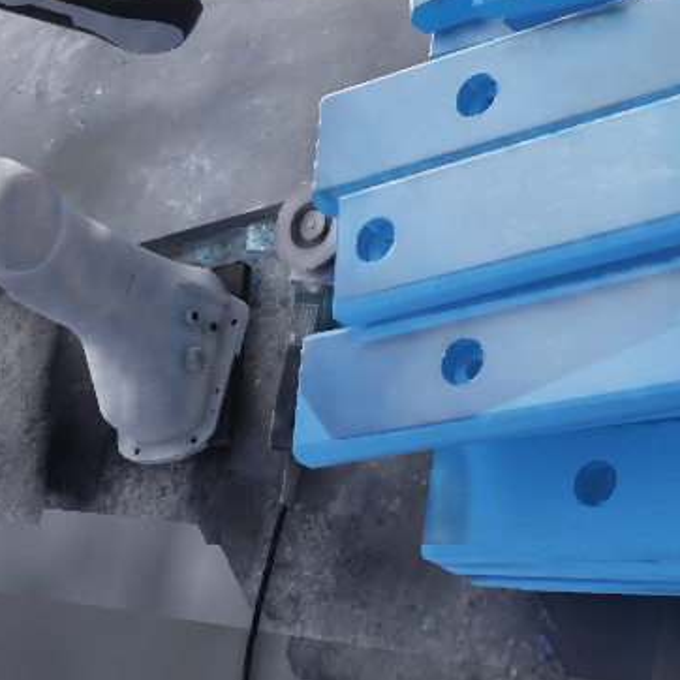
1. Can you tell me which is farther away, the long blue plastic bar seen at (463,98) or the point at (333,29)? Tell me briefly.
The point at (333,29), I'd say.
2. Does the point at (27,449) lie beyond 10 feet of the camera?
no
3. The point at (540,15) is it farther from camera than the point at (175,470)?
no
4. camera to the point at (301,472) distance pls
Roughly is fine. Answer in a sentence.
It's 6 feet away.
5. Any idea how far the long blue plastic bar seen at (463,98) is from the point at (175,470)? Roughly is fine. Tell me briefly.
2 feet or so.
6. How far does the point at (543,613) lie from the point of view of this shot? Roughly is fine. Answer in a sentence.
I'd say 6 feet.
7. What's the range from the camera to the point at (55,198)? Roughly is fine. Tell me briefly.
Estimated at 6 feet.
